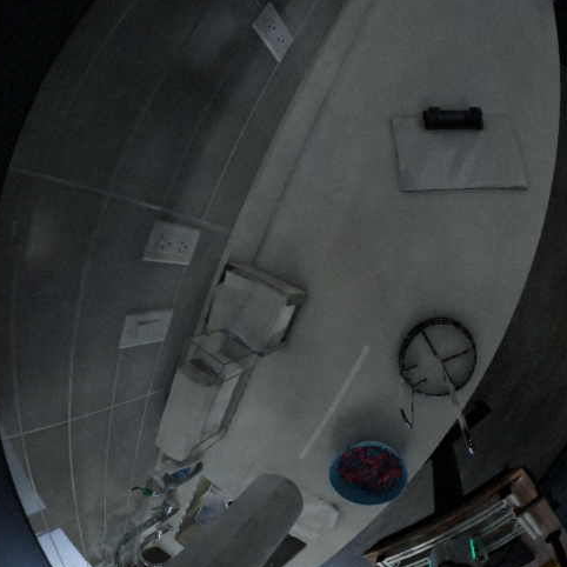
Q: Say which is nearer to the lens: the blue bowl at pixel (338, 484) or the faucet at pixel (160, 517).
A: The blue bowl
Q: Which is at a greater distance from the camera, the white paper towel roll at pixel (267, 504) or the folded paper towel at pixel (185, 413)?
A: The folded paper towel
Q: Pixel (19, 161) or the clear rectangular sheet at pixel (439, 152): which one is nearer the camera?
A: Pixel (19, 161)
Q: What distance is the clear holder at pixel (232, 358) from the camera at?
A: 0.581 m
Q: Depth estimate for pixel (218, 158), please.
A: 0.461 m
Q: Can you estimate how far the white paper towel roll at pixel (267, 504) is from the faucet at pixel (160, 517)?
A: 0.701 m
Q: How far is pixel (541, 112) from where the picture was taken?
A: 0.401 m
